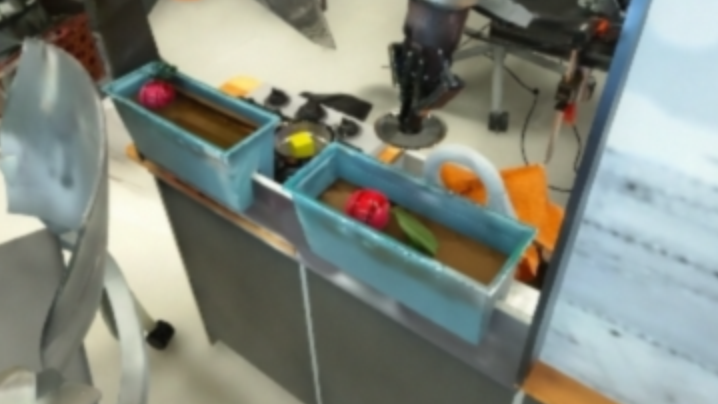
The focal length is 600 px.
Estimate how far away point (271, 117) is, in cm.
78.7
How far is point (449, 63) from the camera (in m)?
0.735
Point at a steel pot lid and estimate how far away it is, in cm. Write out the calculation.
Location: (387, 129)
Endpoints: (374, 125), (445, 134)
Apparent span = sqrt((445 - 374)^2 + (134 - 125)^2) = 72 px
Real span: about 9.9 cm
Depth = focal length * real span / apparent span = 600 * 9.9 / 72 = 82.5 cm
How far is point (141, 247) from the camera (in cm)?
164.0
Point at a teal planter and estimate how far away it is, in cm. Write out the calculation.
Location: (487, 271)
Endpoints: (284, 182), (509, 288)
Apparent span = sqrt((509 - 284)^2 + (288 - 182)^2) = 249 px
Real span: about 26.7 cm
Depth = focal length * real span / apparent span = 600 * 26.7 / 249 = 64.3 cm
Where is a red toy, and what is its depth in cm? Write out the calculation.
Location: (359, 203)
Endpoints: (350, 197), (437, 242)
Apparent span = sqrt((437 - 350)^2 + (242 - 197)^2) = 98 px
Real span: about 10.7 cm
Depth = focal length * real span / apparent span = 600 * 10.7 / 98 = 65.5 cm
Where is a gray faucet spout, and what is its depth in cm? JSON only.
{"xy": [479, 169], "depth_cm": 61.5}
